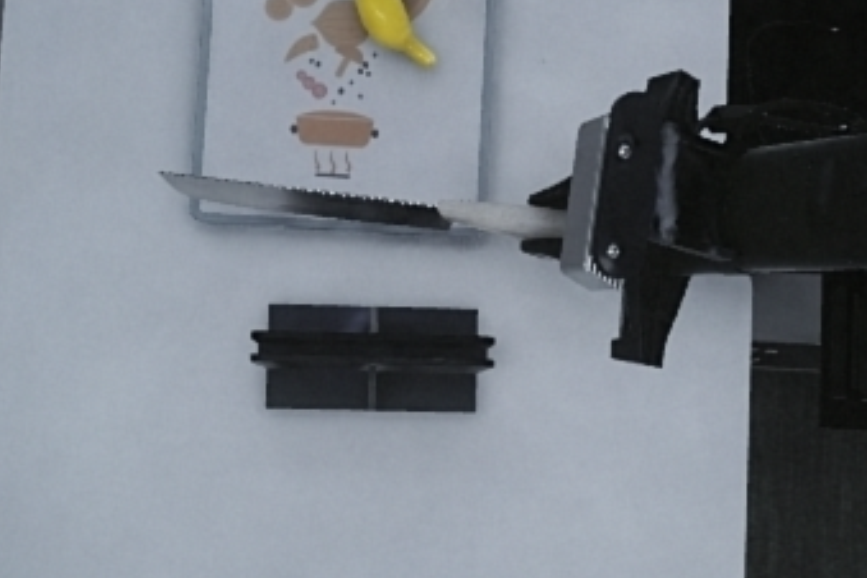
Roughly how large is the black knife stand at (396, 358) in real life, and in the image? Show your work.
Actual span ≈ 15.5 cm
Opposite edges: (250, 355), (493, 361)
Span in the image = √((493 − 250)² + (361 − 355)²) = 243 px
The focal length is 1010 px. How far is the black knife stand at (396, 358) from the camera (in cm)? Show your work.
Depth = focal length × actual span / span in the image = 1010 × 15.5 / 243 = 64.4 cm
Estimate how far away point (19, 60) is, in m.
0.776
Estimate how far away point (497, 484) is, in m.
0.766
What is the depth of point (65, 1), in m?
0.781
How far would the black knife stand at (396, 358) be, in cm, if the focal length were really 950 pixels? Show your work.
Depth = focal length × actual span / span in the image = 950 × 15.5 / 243 = 60.6 cm
